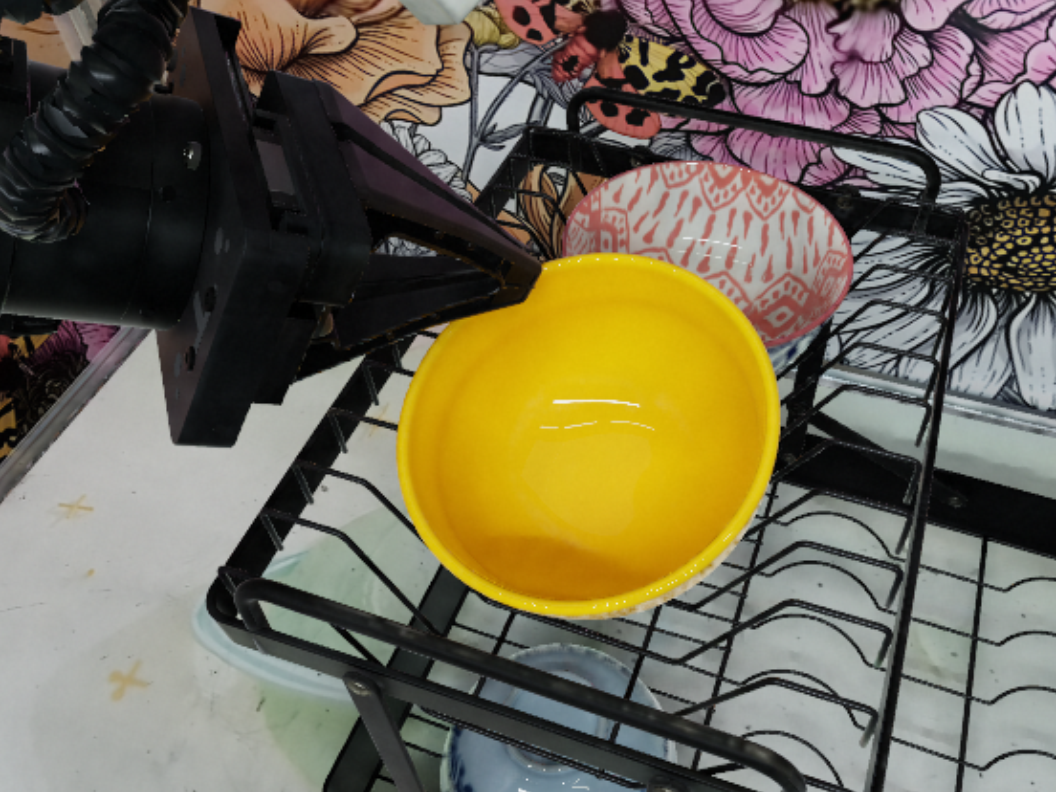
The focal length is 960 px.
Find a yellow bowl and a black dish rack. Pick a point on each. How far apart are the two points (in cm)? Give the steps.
Yellow bowl: at (630, 498), depth ≈ 31.4 cm
Black dish rack: at (963, 502), depth ≈ 54.0 cm
Gap across the image ≈ 19.6 cm
Depth gap = 54.0 - 31.4 = 22.6 cm
Straight-line distance = √(gap across the image² + depth gap²) = √(19.6² + 22.6²) = 29.9 cm
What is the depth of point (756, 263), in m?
0.431
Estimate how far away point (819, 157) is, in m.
0.583
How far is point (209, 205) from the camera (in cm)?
21.5
